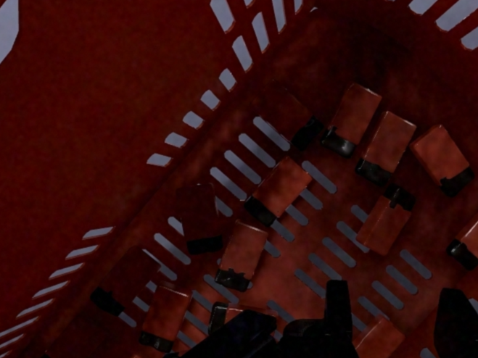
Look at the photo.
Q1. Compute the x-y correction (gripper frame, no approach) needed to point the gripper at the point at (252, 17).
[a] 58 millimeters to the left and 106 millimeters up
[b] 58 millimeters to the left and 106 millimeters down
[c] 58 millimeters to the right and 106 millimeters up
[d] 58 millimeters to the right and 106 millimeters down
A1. a

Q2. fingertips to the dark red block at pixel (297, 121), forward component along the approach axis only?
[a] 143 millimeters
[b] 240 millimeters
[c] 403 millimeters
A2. a

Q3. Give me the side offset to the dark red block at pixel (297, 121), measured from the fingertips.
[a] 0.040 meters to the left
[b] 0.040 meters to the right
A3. a

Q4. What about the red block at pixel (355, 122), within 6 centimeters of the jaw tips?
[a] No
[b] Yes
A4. a

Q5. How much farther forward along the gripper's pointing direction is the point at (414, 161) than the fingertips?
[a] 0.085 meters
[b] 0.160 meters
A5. b

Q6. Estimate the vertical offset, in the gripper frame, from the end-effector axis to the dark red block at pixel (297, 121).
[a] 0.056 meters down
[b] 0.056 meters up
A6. b

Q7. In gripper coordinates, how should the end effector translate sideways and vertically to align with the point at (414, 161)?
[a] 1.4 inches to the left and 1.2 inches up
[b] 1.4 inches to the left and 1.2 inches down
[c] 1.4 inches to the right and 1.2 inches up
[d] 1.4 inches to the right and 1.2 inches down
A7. c

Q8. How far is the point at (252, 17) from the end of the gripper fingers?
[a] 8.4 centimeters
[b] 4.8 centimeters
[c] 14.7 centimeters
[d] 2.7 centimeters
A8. c

